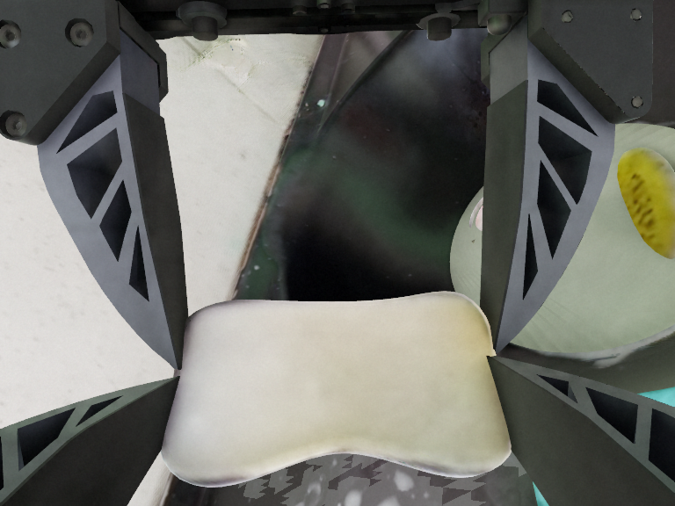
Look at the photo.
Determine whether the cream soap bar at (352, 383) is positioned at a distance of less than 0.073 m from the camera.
No
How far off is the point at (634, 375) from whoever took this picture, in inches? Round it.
About 12 in
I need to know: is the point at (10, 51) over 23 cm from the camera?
No
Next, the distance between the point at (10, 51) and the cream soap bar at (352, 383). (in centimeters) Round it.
About 11 cm
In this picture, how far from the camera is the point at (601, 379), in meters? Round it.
About 0.32 m
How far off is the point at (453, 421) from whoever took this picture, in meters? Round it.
About 0.11 m
